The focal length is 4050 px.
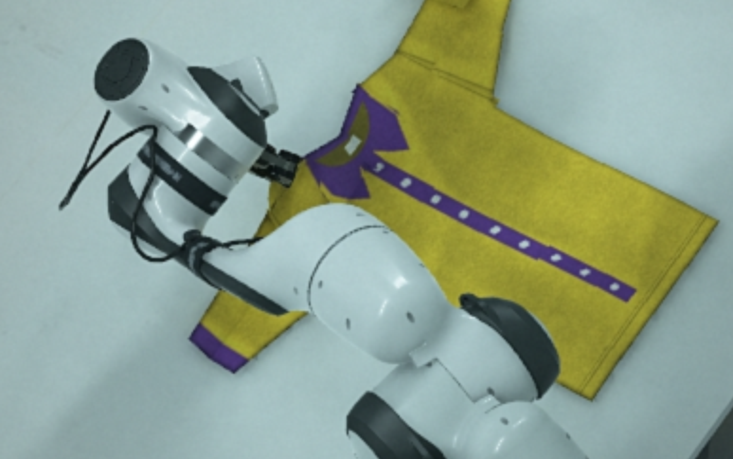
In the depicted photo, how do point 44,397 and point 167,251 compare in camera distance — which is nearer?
point 167,251

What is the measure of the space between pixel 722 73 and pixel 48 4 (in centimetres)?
75.9

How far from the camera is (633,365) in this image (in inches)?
169.14

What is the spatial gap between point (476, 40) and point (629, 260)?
0.325 meters

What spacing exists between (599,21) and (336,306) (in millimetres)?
808

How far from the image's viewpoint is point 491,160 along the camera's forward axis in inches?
174.31

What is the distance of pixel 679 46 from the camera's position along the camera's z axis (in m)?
4.506

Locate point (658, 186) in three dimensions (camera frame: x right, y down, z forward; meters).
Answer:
(0.318, -0.046, 4.411)

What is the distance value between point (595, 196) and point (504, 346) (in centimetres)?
59.5

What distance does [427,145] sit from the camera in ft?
14.566

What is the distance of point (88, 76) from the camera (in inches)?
177.26

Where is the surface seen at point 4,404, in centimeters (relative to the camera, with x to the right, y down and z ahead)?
(-38.2, 18.5, 428.9)

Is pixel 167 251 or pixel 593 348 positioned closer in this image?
pixel 167 251

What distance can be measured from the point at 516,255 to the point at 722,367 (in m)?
0.257

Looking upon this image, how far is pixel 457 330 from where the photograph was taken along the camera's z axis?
383.9 cm

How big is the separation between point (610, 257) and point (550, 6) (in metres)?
0.336

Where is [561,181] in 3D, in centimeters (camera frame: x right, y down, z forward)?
(21.3, -5.3, 441.2)

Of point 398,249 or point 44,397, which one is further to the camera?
point 44,397

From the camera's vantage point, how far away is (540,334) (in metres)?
3.849

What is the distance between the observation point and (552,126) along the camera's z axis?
445.5 cm

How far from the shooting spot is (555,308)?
170.42 inches
